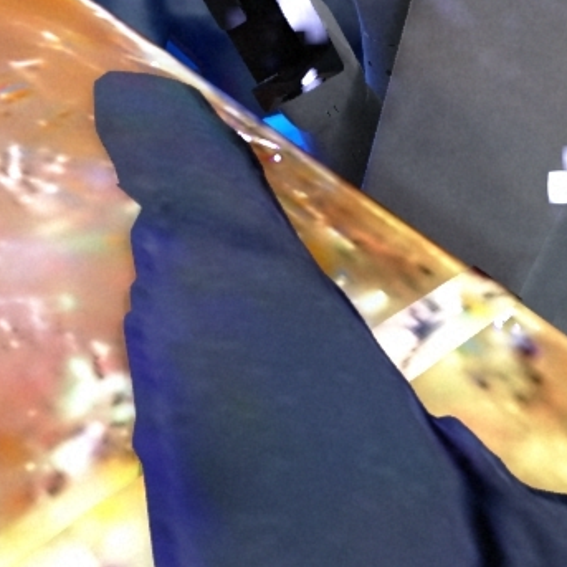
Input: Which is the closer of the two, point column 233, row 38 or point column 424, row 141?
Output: Point column 233, row 38.
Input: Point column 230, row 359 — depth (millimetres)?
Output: About 399 mm.
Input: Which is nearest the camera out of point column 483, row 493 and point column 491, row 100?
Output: Point column 483, row 493.
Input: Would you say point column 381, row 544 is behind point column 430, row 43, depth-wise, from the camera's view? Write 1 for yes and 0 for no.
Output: 0
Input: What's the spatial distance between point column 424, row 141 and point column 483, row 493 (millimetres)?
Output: About 335 mm.
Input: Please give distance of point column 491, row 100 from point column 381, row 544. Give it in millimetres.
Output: About 355 mm.
